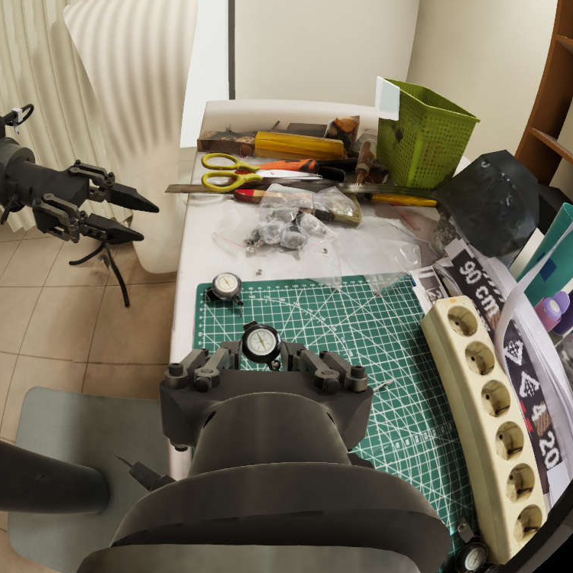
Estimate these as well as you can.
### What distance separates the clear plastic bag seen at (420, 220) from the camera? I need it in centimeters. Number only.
41.4

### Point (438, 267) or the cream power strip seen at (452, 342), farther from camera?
point (438, 267)

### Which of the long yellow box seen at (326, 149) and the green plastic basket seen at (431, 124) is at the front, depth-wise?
green plastic basket

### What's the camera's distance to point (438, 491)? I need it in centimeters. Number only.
19.3

